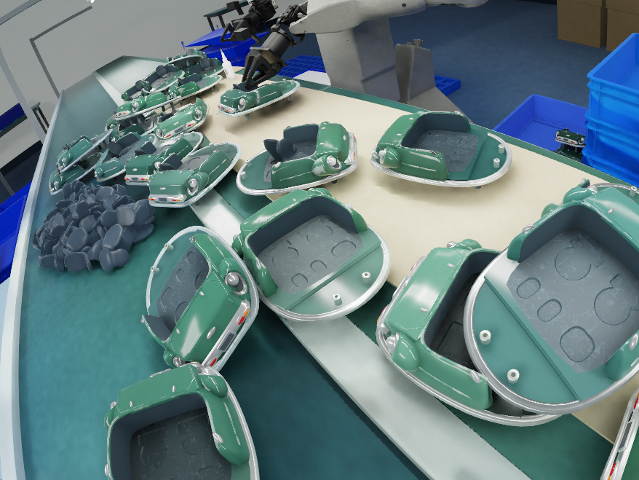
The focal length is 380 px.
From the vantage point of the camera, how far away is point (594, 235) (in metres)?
0.251

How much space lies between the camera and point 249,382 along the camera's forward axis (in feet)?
1.228

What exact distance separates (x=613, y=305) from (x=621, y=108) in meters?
0.697

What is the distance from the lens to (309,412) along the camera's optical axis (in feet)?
1.099

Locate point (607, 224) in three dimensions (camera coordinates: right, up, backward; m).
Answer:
(0.215, 0.010, -0.229)

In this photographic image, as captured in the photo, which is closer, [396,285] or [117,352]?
[396,285]

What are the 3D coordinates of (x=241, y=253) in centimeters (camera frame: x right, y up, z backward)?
(-8.6, -1.6, -42.0)

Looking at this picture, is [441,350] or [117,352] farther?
[117,352]

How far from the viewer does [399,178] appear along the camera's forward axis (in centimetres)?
53.2

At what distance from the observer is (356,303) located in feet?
1.163

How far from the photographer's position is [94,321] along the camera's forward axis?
1.643 ft

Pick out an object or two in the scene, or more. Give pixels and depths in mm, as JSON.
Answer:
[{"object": "dark blue-grey seat", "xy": [70, 261], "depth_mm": 593}, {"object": "green toy car shell", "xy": [252, 98], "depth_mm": 752}]

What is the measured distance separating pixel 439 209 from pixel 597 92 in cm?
58.8

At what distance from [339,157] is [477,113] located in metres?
1.892

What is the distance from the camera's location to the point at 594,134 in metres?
0.722

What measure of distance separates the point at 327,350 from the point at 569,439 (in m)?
0.239

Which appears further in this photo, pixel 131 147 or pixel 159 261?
pixel 131 147

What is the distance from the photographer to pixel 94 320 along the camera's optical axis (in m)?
0.502
